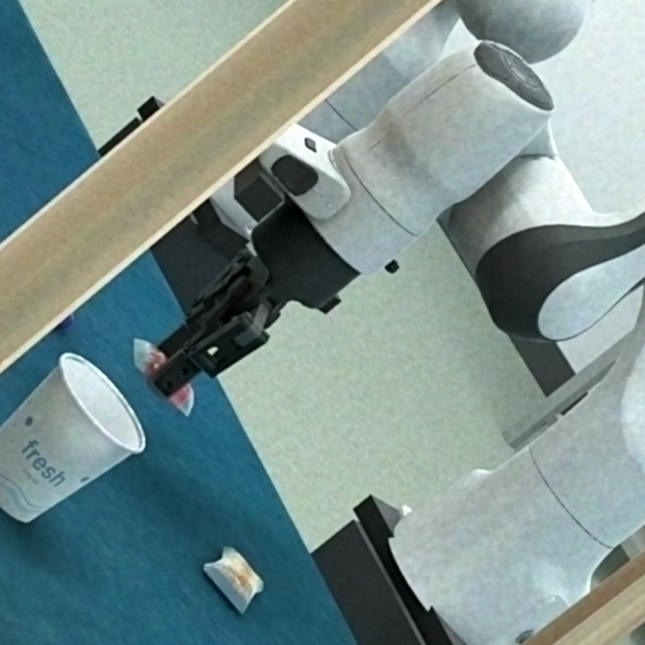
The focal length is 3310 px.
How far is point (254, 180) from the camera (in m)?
2.30
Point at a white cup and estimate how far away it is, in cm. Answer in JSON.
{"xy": [83, 446], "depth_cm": 212.2}
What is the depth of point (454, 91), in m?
2.29
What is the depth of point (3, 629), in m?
2.02
